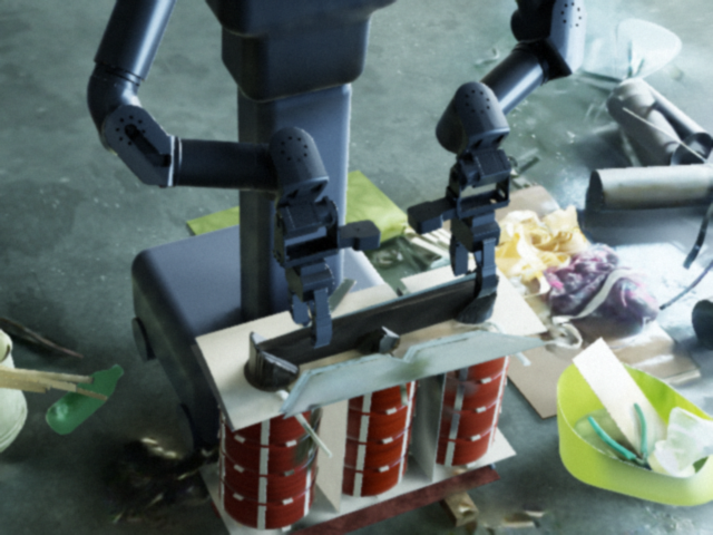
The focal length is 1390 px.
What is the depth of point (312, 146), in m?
2.16
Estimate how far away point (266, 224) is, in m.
2.55
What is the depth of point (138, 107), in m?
2.08
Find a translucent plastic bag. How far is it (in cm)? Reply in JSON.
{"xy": [681, 434], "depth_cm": 274.9}
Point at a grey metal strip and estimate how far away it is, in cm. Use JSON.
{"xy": [319, 389], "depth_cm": 231.5}
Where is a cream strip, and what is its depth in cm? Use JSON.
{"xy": [604, 381], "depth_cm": 289.1}
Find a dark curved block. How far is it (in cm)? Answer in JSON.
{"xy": [270, 372], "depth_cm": 237.6}
